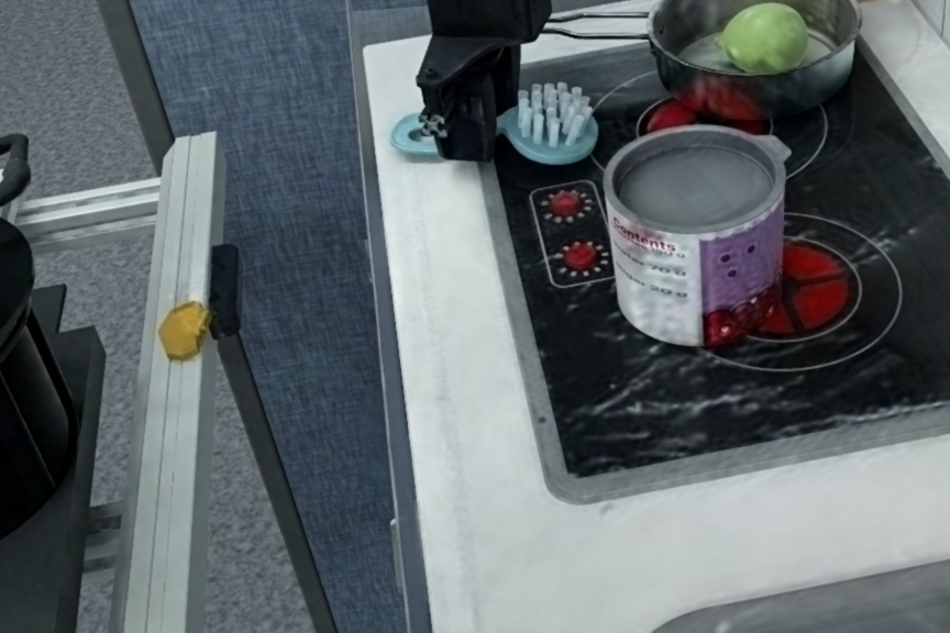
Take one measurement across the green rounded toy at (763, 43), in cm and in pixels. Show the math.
True span ~ 3.6 cm
Opposite edges: (739, 68), (795, 11)
Span in the image = sqrt((795 - 739)**2 + (68 - 11)**2) = 80 px
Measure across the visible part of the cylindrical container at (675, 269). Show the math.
True span ~ 6.1 cm
Opposite edges: (614, 272), (782, 264)
Span in the image = sqrt((782 - 614)**2 + (272 - 264)**2) = 168 px
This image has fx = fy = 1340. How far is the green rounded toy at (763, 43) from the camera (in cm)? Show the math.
Depth = focal length * true span / span in the image = 1340 * 3.6 / 80 = 60.3 cm
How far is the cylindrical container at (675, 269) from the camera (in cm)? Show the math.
Depth = focal length * true span / span in the image = 1340 * 6.1 / 168 = 48.7 cm
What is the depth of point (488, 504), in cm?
45.3
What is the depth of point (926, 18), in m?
0.663
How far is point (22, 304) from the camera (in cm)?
41.6
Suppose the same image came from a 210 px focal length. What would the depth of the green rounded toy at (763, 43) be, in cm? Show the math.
Depth = focal length * true span / span in the image = 210 * 3.6 / 80 = 9.4 cm
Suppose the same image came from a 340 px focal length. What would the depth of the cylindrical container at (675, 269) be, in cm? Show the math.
Depth = focal length * true span / span in the image = 340 * 6.1 / 168 = 12.3 cm
